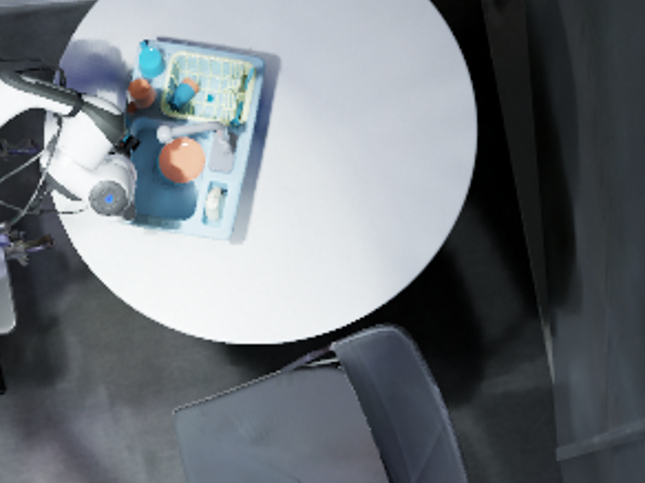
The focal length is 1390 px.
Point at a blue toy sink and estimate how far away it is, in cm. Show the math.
Pixel: (221, 140)
Edge pixels: (170, 233), (201, 46)
Span in pixels = √((201 - 170)² + (233 - 46)²) = 190 px
True span ≈ 40.0 cm
Depth = focal length · true span / span in pixels = 1390 · 40.0 / 190 = 292.6 cm
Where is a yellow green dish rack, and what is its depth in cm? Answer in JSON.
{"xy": [246, 111], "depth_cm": 284.8}
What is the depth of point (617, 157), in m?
2.966
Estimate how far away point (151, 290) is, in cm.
293.6
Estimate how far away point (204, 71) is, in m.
2.936
